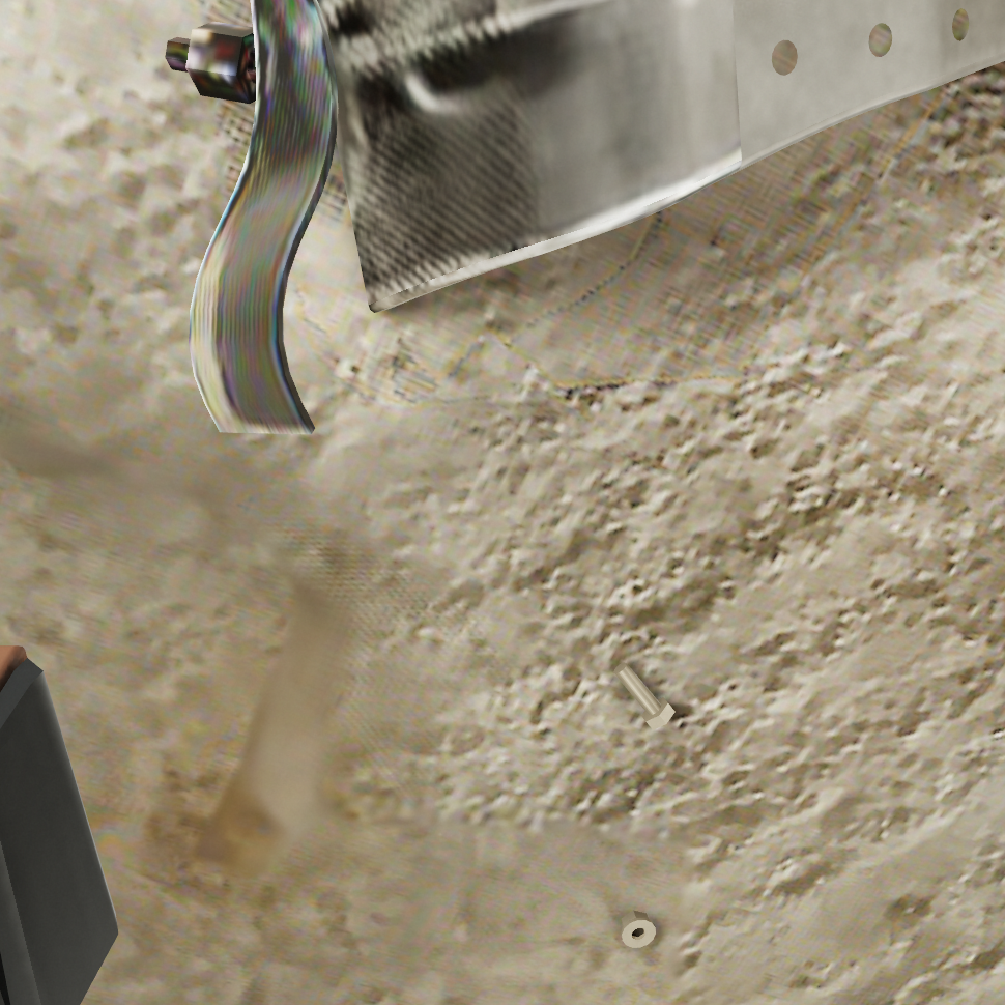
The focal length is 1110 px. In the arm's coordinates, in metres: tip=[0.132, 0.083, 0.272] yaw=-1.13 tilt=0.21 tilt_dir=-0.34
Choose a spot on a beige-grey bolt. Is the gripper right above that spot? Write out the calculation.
Beige-grey bolt: at (645, 699)
Where the gripper would land: (395, 253)
Offset right in the image ≈ 0.087 m
Offset up in the image ≈ -0.166 m
Image right, in the arm's axes = (cos(yaw), sin(yaw)) = (cos(-1.13), sin(-1.13)) = (0.427, -0.904)
Image up, in the arm's axes = (-sin(yaw), cos(yaw)) = (0.904, 0.427)
Move = offset right × image right + offset up × image up = 0.087 × (0.427, -0.904) + (-0.166) × (0.904, 0.427) = (-0.113, -0.150) m
Target = tip + move = (0.132, 0.083) + (-0.113, -0.150) = (0.019, -0.067) m
Distance to move = √((-0.113)² + (-0.150)²) = 0.188 m
Lined up (within 0.02 m)? 0.188 ≥ 0.02, so no
